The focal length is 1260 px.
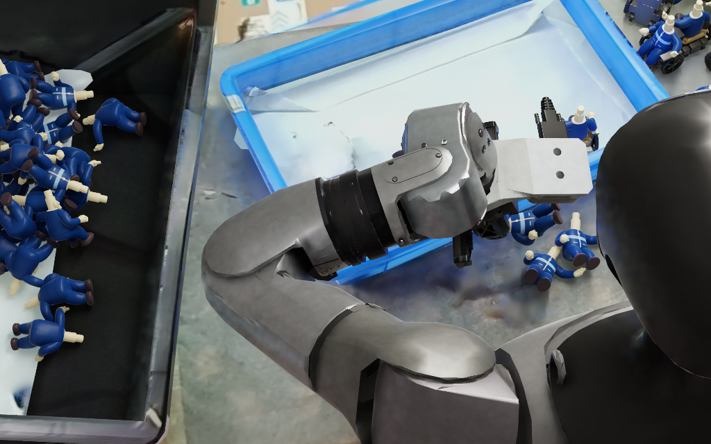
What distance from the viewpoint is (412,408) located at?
0.724 meters

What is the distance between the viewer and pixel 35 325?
1.074m

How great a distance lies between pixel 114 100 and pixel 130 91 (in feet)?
0.109

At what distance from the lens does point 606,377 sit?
0.701 m

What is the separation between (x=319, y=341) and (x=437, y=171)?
149 millimetres

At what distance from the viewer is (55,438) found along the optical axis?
945 millimetres

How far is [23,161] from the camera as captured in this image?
1.122 meters

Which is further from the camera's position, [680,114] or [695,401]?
[695,401]

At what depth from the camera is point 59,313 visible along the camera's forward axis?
1090 millimetres

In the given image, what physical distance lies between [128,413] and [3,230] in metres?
0.205

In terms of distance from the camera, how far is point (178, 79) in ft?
4.004

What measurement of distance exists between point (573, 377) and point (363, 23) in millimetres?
580

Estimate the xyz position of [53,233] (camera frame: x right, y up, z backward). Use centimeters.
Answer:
(-26.5, -1.0, -110.7)

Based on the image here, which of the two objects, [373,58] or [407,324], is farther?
[373,58]

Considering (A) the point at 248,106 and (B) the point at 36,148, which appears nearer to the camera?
(B) the point at 36,148

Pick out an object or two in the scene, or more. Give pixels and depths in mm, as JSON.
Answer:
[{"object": "doll", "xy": [48, 177], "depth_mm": 1118}, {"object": "blue figurine", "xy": [572, 236], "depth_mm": 1125}]

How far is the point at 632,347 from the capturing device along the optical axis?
27.43 inches

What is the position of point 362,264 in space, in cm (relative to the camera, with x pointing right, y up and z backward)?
(0.6, -3.6, -107.2)
